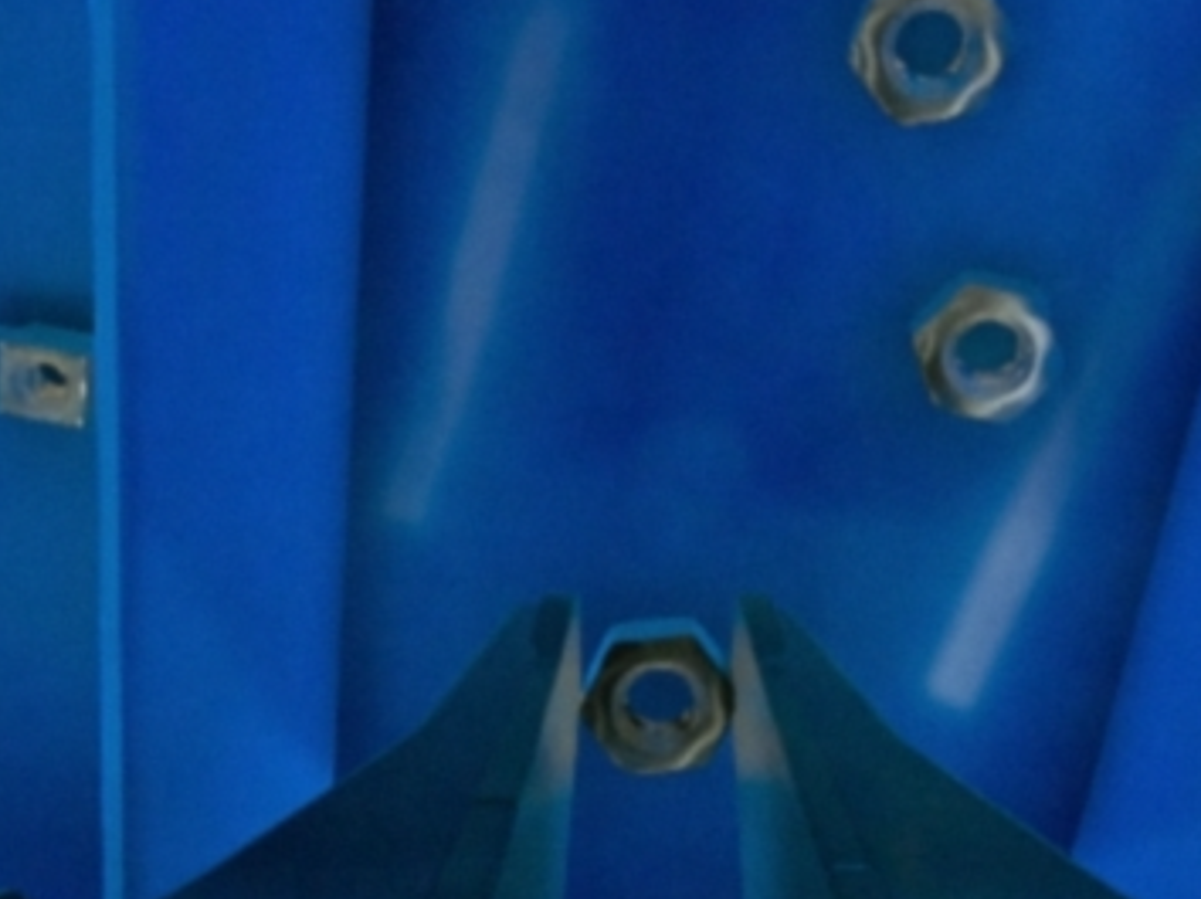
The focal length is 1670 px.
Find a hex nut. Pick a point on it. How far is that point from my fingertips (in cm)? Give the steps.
Where the fingertips would meet: at (662, 589), depth ≈ 13.7 cm
Hex nut: at (636, 731), depth ≈ 14.6 cm
Forward = object depth − fingertip depth = 14.6 − 13.7 = 0.9 cm
Right of the fingertips ≈ -0.3 cm
Down from the fingertips ≈ 1.3 cm
Total distance = √(forward² + right² + down²) = √(0.9² + (-0.3)² + 1.3²) = 1.6 cm
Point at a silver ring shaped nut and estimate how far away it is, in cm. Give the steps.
Pixel: (944, 374)
Edges: (963, 268), (1009, 420)
Apparent span = √((1009 − 963)² + (420 − 268)²) = 159 px
True span ≈ 1.5 cm
Depth = focal length × true span ÷ apparent span = 1670 × 1.5 ÷ 159 = 15.8 cm
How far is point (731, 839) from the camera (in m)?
0.180
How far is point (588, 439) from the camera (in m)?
0.162
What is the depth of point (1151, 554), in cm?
16.5
